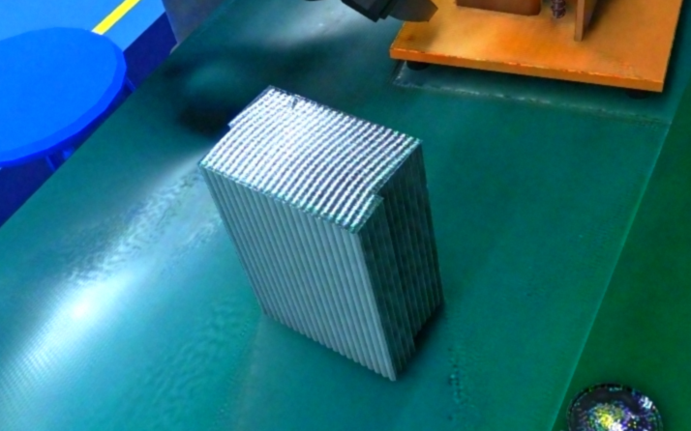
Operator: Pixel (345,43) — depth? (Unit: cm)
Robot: 62.6 cm
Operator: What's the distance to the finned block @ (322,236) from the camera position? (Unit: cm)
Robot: 34.9 cm
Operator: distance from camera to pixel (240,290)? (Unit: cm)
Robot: 47.5 cm
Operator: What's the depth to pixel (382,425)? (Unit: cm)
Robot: 40.2 cm
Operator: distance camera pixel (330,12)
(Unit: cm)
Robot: 65.8 cm
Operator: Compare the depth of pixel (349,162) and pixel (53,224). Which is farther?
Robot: Pixel (53,224)
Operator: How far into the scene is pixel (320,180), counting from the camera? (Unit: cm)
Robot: 35.5 cm
